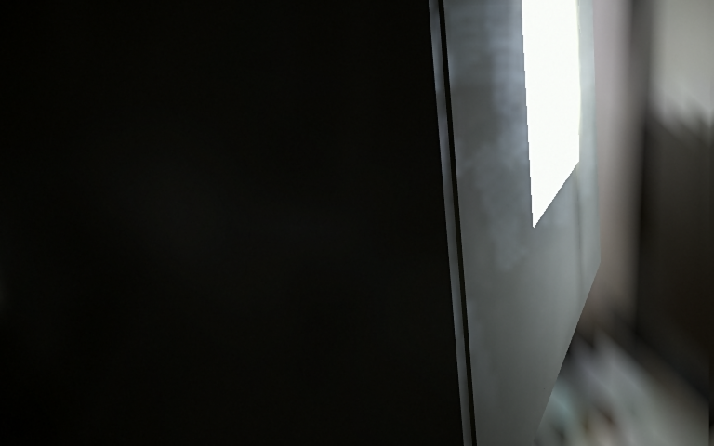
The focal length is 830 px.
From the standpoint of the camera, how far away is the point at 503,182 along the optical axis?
3414mm

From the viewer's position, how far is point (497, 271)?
332.9 centimetres

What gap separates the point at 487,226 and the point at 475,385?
60.0 cm

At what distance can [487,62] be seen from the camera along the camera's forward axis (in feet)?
10.389

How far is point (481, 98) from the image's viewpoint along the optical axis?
3.079 m

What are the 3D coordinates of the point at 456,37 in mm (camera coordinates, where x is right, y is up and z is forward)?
(334, 619, 2783)

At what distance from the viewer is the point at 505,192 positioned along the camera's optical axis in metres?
3.446

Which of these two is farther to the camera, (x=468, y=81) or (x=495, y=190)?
(x=495, y=190)

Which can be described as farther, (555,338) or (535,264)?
(555,338)

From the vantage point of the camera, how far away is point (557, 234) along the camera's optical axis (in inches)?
181.99

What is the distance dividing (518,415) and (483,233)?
1.023 metres

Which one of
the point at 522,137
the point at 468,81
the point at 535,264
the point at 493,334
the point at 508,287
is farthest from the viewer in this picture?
the point at 535,264

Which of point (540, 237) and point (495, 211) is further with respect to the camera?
point (540, 237)

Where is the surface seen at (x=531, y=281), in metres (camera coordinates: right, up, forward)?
(0.826, -0.275, 3.953)

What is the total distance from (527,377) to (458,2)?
187.1cm

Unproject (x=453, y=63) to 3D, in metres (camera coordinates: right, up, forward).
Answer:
(0.317, 0.525, 2.744)

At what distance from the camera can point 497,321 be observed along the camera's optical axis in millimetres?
3332

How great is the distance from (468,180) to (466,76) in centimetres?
36.1

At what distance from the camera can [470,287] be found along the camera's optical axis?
295.5 cm

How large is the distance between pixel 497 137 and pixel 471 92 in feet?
1.360

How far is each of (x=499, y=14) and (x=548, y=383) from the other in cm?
203.2

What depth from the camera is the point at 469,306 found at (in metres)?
2.944

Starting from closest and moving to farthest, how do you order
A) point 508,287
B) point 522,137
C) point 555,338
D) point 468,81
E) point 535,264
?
point 468,81, point 508,287, point 522,137, point 535,264, point 555,338
